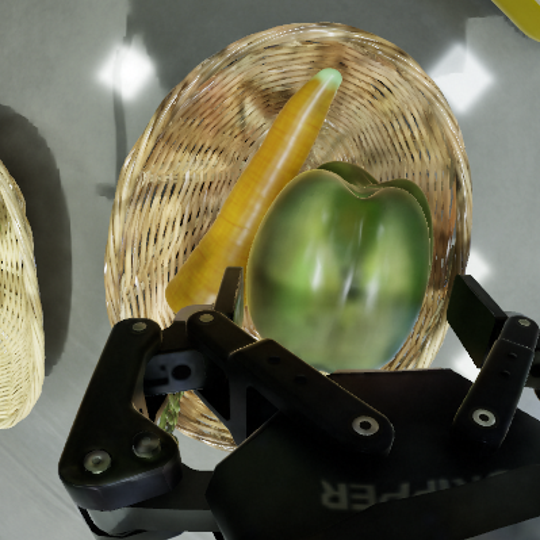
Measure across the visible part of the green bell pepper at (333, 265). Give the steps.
True size: about 7.0 cm
Edges: (253, 243), (424, 292)
Apparent size = sqrt((424 - 253)^2 + (292 - 243)^2) = 178 px
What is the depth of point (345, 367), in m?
0.156
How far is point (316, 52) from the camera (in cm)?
15.2
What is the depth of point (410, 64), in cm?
14.1
